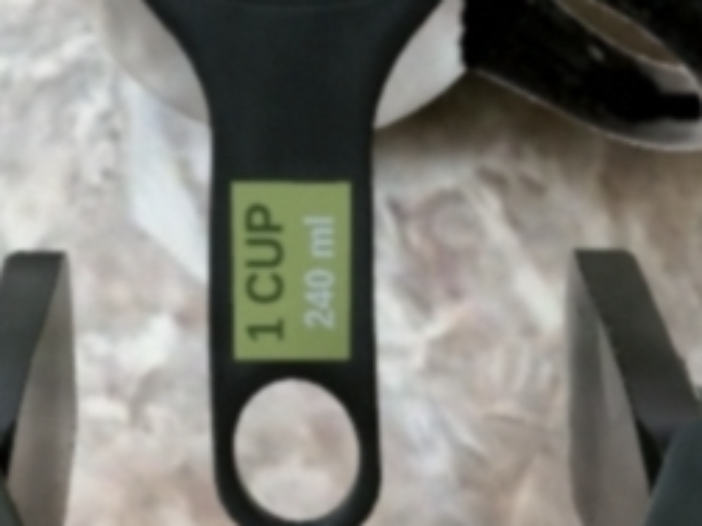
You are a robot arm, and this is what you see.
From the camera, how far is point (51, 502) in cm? 16.9 cm
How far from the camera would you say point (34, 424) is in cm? 16.2 cm
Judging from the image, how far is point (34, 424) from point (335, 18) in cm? 7.1 cm
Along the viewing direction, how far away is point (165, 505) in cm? 30.6 cm
